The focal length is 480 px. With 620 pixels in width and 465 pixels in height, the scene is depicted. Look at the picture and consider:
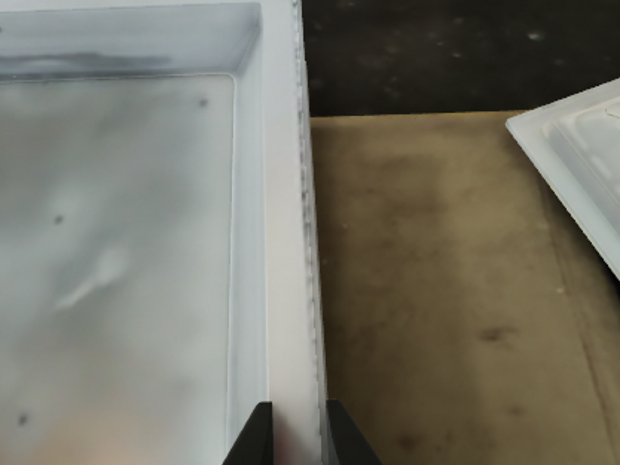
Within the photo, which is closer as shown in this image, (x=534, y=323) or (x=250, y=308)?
(x=250, y=308)

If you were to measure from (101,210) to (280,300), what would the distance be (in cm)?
6.7

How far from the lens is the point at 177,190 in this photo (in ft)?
0.48

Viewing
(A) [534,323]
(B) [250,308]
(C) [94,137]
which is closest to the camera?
(B) [250,308]

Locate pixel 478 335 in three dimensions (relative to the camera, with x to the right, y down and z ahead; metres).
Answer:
(0.057, 0.034, 0.171)

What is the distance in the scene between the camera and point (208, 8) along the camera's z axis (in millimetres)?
147

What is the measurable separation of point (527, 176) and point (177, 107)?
136 mm

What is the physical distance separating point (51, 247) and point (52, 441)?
0.168 feet

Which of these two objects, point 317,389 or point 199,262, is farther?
point 199,262

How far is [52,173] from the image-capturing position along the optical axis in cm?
14.6

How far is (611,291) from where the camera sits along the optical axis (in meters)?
0.17

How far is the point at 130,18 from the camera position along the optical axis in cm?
14.8

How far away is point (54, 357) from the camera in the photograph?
0.421 feet

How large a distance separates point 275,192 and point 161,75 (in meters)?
0.07

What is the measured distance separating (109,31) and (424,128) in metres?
0.13

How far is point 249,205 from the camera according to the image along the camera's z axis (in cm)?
13.8

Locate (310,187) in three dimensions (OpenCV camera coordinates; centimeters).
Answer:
(0.0, -1.2, 12.4)

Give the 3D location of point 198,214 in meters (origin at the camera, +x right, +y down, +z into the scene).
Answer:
(-0.033, -0.006, 0.143)

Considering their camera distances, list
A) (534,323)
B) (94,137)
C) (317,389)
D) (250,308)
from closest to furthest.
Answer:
(317,389)
(250,308)
(94,137)
(534,323)

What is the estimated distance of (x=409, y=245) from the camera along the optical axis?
18.3cm

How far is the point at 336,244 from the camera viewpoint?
18.4 cm

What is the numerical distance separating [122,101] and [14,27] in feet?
0.14
